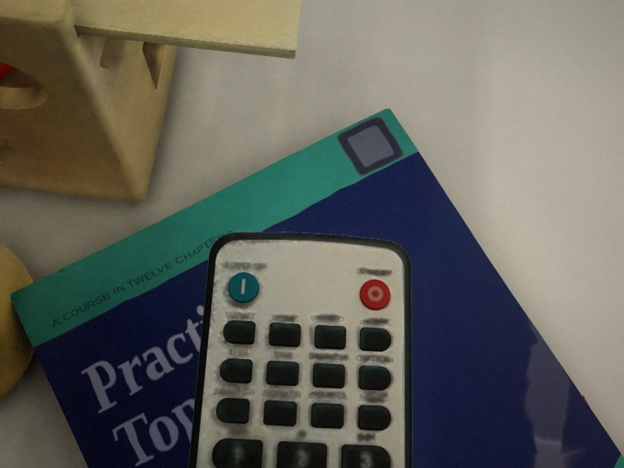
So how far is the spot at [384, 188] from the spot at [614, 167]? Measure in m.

0.149 meters.

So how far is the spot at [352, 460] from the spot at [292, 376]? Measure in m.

0.022 meters.

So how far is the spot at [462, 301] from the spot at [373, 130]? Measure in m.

0.087 meters.

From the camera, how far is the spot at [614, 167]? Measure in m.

0.359 meters.

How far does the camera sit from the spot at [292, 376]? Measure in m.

0.149 meters.

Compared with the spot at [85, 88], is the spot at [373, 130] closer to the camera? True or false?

False.

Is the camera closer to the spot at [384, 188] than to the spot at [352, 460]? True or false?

False.

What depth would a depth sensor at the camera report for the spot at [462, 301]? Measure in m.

0.276 meters.

